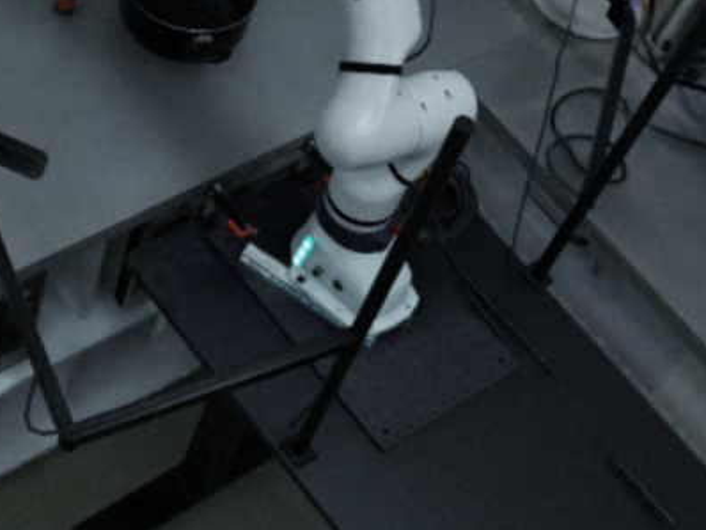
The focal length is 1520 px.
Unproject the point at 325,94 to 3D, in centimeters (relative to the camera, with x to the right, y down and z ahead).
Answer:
(-5.0, -30.5, 275.9)

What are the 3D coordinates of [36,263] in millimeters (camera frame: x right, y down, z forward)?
(-499, -3, 2390)

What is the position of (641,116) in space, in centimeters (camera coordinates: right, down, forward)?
(41.7, -21.5, 224.6)

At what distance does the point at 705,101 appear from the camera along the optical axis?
3022 millimetres

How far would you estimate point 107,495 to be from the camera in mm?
3193

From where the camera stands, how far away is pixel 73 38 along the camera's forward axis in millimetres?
2674

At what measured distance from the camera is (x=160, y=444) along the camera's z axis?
329.9 centimetres

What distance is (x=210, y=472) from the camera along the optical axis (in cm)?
308.2

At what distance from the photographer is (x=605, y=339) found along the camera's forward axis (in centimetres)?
289.5

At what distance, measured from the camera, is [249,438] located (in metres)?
3.249

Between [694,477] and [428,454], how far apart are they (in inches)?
17.67

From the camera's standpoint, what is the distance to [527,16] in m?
3.025

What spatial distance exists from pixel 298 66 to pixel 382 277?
0.970m

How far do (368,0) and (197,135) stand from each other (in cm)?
62.4

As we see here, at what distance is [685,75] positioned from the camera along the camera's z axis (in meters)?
3.014

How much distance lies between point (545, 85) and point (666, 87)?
2.435 ft
